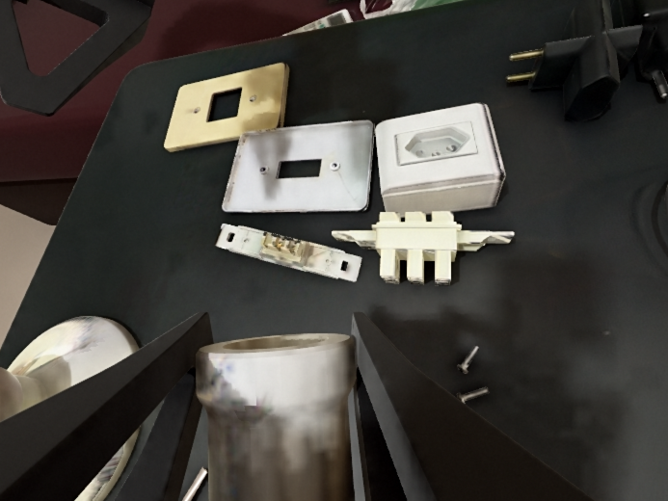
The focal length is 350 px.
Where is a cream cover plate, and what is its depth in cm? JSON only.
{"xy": [255, 113], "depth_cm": 32.0}
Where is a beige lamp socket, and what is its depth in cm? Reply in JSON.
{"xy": [302, 441], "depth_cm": 7.3}
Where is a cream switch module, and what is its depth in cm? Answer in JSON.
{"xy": [399, 242], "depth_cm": 20.3}
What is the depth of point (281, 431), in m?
0.073
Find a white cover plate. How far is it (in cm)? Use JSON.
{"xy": [343, 194], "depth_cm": 26.1}
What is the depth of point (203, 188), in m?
0.311
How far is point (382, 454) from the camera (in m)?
0.078
